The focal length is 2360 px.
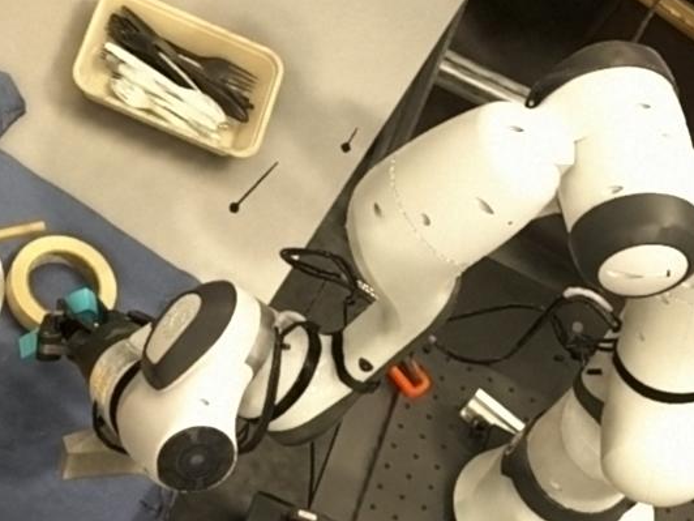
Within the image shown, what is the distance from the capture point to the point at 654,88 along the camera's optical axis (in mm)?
1886

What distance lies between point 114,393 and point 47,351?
147mm

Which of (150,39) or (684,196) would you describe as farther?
(150,39)

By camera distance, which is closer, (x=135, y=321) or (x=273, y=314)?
(x=273, y=314)

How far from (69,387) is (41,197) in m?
0.222

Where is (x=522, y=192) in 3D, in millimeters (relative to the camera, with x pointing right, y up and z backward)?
(136, 52, -1840)

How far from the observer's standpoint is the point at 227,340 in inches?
79.12

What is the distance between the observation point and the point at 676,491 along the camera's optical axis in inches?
81.90

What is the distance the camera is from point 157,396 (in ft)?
6.645

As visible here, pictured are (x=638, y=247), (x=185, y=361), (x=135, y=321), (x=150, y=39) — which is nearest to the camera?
(x=638, y=247)

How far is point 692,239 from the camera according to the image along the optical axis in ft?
5.981

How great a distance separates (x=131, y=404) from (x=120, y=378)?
0.045 m

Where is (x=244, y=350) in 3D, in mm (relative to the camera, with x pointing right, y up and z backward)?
(-88, -77, -2017)

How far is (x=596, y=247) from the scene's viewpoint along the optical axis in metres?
1.819

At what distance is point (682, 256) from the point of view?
5.993 feet

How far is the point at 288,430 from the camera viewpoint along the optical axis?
6.803ft

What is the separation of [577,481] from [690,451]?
0.203 meters

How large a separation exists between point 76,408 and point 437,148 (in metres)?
0.682

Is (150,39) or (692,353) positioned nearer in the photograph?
(692,353)

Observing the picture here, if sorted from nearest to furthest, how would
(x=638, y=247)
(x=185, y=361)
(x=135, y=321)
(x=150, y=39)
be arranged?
(x=638, y=247) → (x=185, y=361) → (x=135, y=321) → (x=150, y=39)

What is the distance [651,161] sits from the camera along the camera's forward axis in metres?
1.834

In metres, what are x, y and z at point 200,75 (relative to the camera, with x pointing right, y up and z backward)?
(-0.163, 0.206, -2.627)

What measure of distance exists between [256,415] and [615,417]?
316 millimetres
